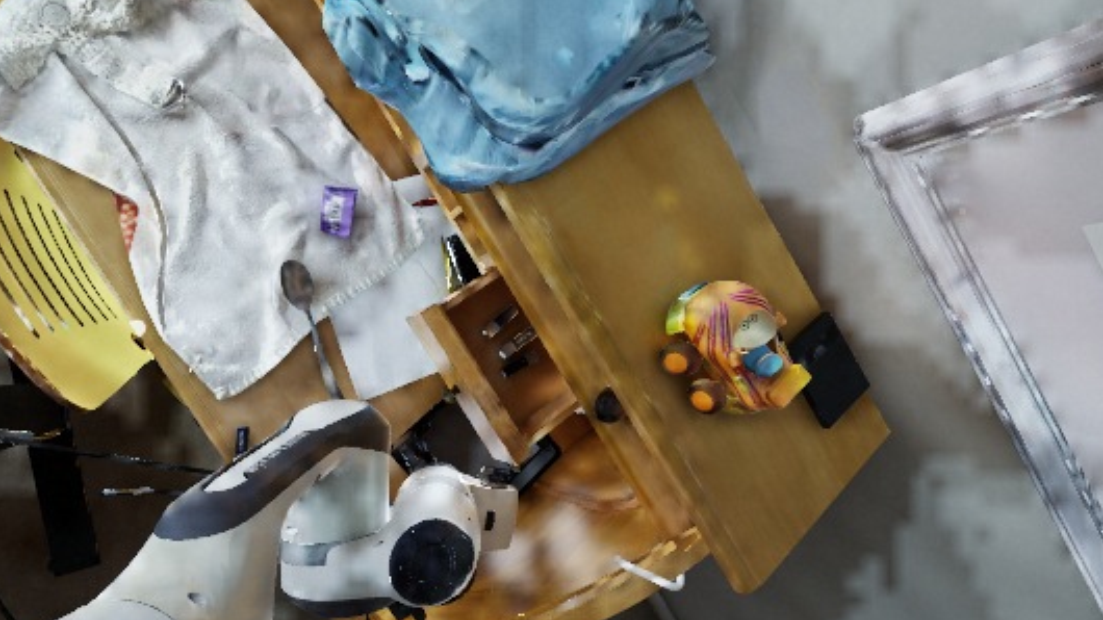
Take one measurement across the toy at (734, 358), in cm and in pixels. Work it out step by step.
Real size ≈ 12.3 cm
Edges: (686, 292), (769, 405)
Apparent size = sqrt((769 - 686)^2 + (405 - 292)^2) = 140 px
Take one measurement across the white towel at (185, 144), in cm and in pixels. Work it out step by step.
Real size ≈ 30.0 cm
Edges: (114, 201), (295, 57)
Apparent size = sqrt((295 - 114)^2 + (201 - 57)^2) = 231 px
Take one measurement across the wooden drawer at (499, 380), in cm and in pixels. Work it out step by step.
Real size ≈ 19.3 cm
Edges: (448, 295), (536, 442)
Apparent size = sqrt((536 - 448)^2 + (442 - 295)^2) = 171 px
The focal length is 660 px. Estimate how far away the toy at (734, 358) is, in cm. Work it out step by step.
Distance = focal length * real size / apparent size = 660 * 12.3 / 140 = 58.0 cm
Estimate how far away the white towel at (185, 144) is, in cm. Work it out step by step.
Distance = focal length * real size / apparent size = 660 * 30.0 / 231 = 85.7 cm
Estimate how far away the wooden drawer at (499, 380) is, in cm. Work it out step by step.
Distance = focal length * real size / apparent size = 660 * 19.3 / 171 = 74.5 cm
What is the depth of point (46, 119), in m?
0.792
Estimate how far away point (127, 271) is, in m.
0.808
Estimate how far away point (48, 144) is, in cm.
78.5
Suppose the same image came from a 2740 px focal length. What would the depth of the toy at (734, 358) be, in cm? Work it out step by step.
Distance = focal length * real size / apparent size = 2740 * 12.3 / 140 = 240.7 cm
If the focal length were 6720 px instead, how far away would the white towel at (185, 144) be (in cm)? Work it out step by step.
Distance = focal length * real size / apparent size = 6720 * 30.0 / 231 = 872.7 cm
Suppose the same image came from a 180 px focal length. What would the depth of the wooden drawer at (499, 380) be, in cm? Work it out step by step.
Distance = focal length * real size / apparent size = 180 * 19.3 / 171 = 20.3 cm
